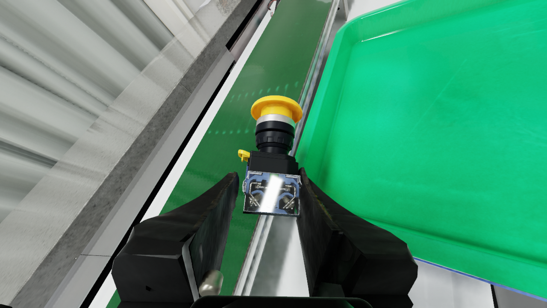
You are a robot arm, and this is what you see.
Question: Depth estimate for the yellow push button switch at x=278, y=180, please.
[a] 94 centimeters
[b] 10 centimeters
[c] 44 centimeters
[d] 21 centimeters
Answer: [b]

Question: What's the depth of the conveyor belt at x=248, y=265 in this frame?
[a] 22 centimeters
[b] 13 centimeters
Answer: [b]

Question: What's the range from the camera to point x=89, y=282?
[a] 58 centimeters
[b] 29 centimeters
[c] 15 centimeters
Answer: [b]

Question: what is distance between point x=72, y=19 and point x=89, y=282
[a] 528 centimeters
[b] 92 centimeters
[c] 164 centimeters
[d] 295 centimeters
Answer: [b]

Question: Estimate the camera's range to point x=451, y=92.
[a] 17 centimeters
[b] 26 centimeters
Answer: [a]

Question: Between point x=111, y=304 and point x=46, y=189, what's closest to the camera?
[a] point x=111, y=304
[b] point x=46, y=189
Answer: [a]

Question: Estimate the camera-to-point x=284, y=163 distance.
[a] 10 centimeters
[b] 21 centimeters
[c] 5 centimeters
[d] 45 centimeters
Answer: [a]

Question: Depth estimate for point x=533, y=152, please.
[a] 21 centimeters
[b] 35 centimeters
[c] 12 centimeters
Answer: [c]

